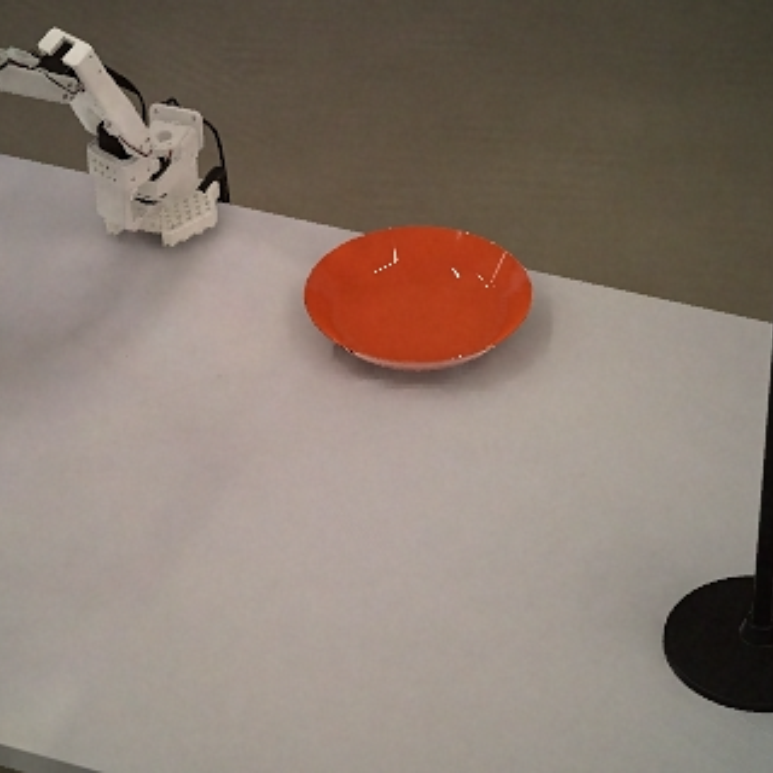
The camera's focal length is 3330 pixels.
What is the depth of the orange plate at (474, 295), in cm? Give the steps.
Physical size ≈ 19.8 cm
Edge pixels: (304, 298), (531, 298)
Apparent size = 531 - 304 = 227 px
Depth = focal length × physical size / apparent size = 3330 × 19.8 / 227 = 290.5 cm
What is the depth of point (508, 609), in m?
2.627
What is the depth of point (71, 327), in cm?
293.0
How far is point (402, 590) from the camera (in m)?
2.648
